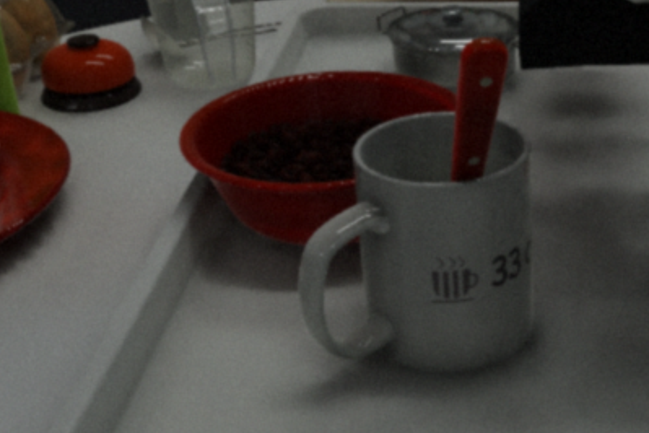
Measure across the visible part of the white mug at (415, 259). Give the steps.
Physical size ≈ 12.1 cm
Edges: (415, 113), (415, 367)
Apparent size = 367 - 113 = 254 px
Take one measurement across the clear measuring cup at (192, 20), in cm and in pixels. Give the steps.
Physical size ≈ 7.3 cm
Edges: (152, 20), (255, 20)
Apparent size = 255 - 152 = 103 px
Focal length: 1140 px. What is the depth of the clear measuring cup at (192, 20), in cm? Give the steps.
Distance = focal length * physical size / apparent size = 1140 * 7.3 / 103 = 80.8 cm
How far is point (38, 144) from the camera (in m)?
0.724
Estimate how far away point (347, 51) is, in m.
0.911
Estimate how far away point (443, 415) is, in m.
0.498
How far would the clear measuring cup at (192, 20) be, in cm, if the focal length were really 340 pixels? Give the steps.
Distance = focal length * physical size / apparent size = 340 * 7.3 / 103 = 24.1 cm
